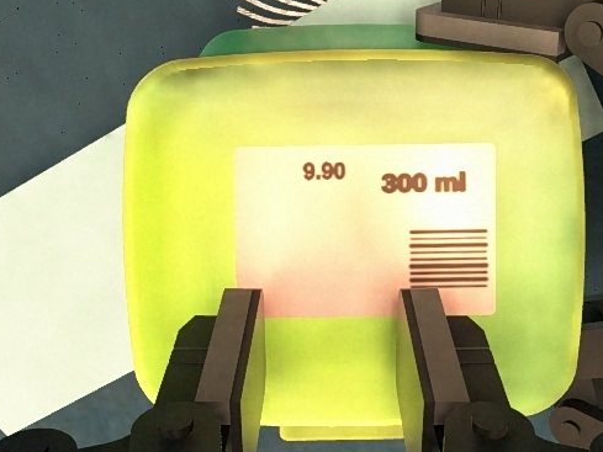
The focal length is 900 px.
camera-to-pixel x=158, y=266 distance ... 172 mm
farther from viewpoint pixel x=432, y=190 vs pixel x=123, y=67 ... Pixel x=123, y=67
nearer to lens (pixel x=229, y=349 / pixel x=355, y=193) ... Pixel x=229, y=349
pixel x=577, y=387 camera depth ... 218 mm
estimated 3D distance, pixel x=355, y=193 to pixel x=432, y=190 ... 14 mm
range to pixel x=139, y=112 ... 171 mm
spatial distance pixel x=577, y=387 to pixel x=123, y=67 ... 143 mm
